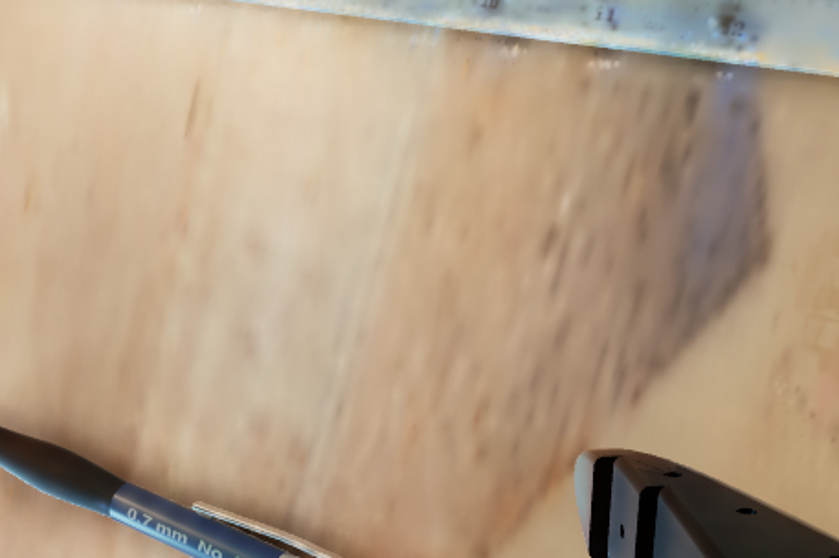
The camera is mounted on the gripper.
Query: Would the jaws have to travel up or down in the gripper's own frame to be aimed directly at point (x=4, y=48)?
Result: Up
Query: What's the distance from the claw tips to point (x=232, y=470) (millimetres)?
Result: 130mm
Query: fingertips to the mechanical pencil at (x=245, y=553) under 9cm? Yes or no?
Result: No
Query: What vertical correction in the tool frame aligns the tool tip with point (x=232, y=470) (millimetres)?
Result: Down: 49mm
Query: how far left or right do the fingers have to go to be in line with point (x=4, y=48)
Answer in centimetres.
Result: Left: 11.0cm
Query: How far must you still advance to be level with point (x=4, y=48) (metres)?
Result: 0.180m
